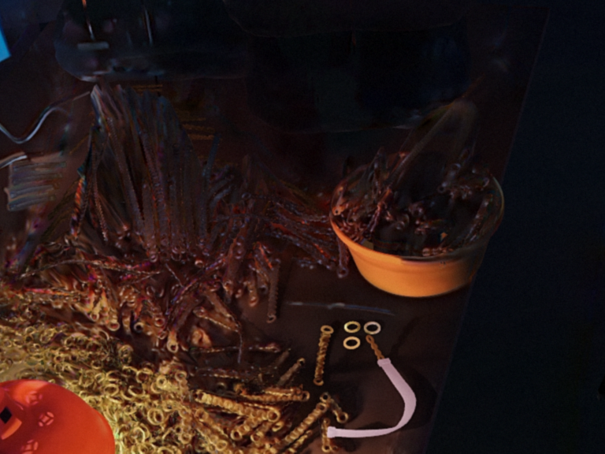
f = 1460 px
3D distance between the pink strap near 408,407 and the gold chain near 306,421: 0.17 meters
viewer distance to the pink strap near 408,407: 2.35 meters
dist pixel 413,179 to pixel 283,223: 0.25 meters
the gold chain near 306,421 observed depth: 2.35 meters
